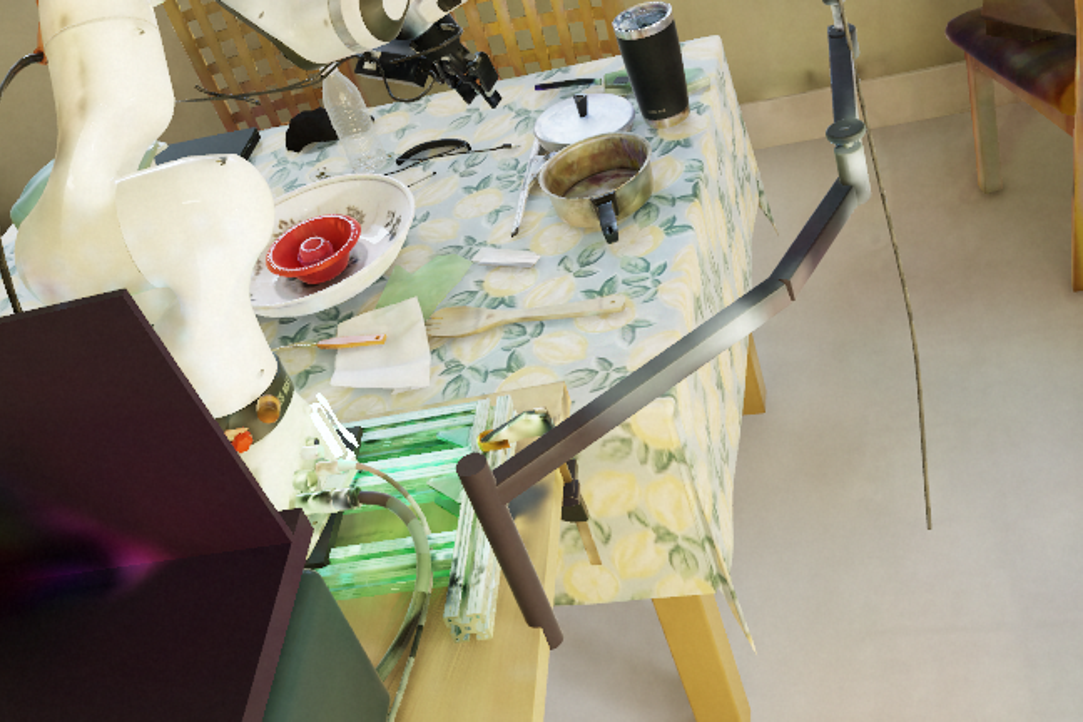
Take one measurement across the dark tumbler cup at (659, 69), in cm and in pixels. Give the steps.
Physical span ≈ 8.3 cm
Edge pixels: (628, 79), (683, 63)
Span in the image = sqrt((683 - 628)^2 + (79 - 63)^2) = 57 px
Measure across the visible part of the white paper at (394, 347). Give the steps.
Physical span ≈ 13.2 cm
Edge pixels: (336, 360), (427, 340)
Span in the image = sqrt((427 - 336)^2 + (360 - 340)^2) = 93 px
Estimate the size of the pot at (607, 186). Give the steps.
Physical span ≈ 16.8 cm
Edge pixels: (566, 223), (632, 132)
Span in the image = sqrt((632 - 566)^2 + (223 - 132)^2) = 112 px
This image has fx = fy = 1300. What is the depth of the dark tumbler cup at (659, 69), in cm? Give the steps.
Distance = focal length * physical span / span in the image = 1300 * 8.3 / 57 = 189.3 cm
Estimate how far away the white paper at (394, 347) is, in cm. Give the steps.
Distance = focal length * physical span / span in the image = 1300 * 13.2 / 93 = 184.5 cm
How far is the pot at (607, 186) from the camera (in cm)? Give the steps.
Distance = focal length * physical span / span in the image = 1300 * 16.8 / 112 = 195.0 cm
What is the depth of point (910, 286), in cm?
263.4
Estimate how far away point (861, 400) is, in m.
2.437
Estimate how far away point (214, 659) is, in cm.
96.0
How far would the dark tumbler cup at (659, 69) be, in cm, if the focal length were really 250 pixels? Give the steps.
Distance = focal length * physical span / span in the image = 250 * 8.3 / 57 = 36.4 cm
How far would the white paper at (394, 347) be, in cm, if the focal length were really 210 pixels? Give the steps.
Distance = focal length * physical span / span in the image = 210 * 13.2 / 93 = 29.8 cm
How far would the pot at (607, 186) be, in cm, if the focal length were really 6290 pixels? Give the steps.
Distance = focal length * physical span / span in the image = 6290 * 16.8 / 112 = 943.5 cm
